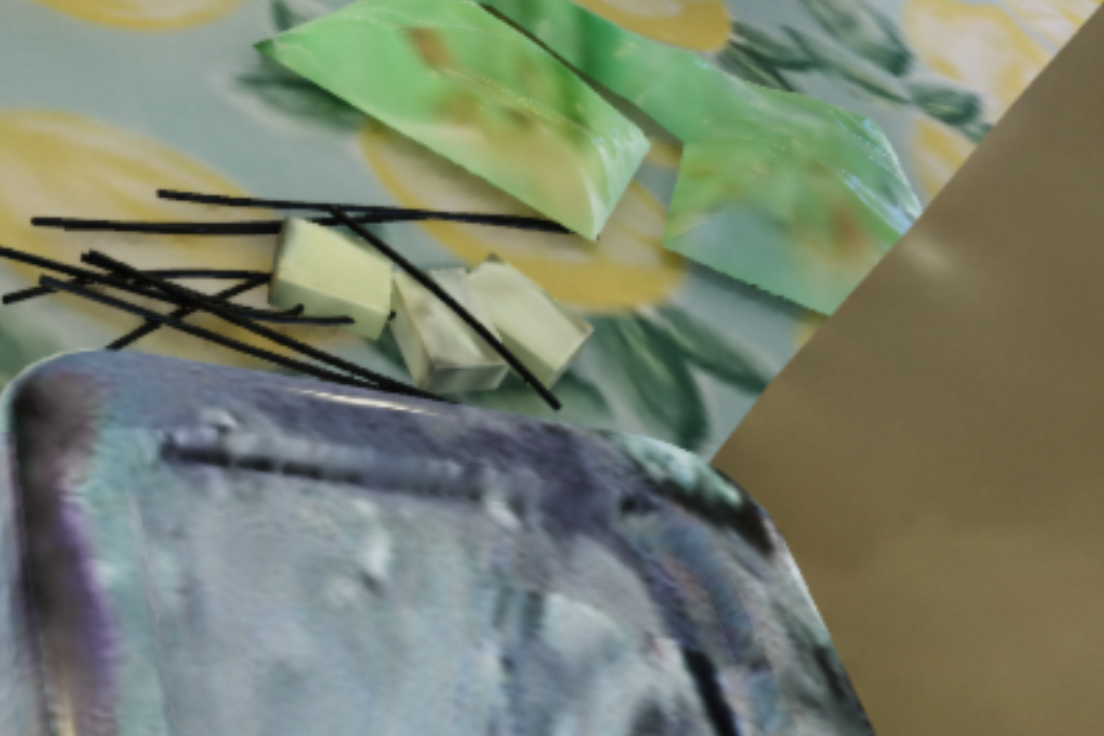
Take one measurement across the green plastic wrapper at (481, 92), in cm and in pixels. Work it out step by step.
True size ~ 7.9 cm
Endpoints: (337, 10), (631, 178)
Size in the image = sqrt((631 - 337)**2 + (178 - 10)**2) = 339 px
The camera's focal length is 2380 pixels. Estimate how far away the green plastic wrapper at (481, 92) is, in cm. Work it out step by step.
Distance from the camera = focal length * true size / size in the image = 2380 * 7.9 / 339 = 55.5 cm
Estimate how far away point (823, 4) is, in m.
0.721
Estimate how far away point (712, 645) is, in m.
0.351
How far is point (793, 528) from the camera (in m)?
0.436
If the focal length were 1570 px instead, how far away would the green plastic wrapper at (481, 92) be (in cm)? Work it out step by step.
Distance from the camera = focal length * true size / size in the image = 1570 * 7.9 / 339 = 36.6 cm
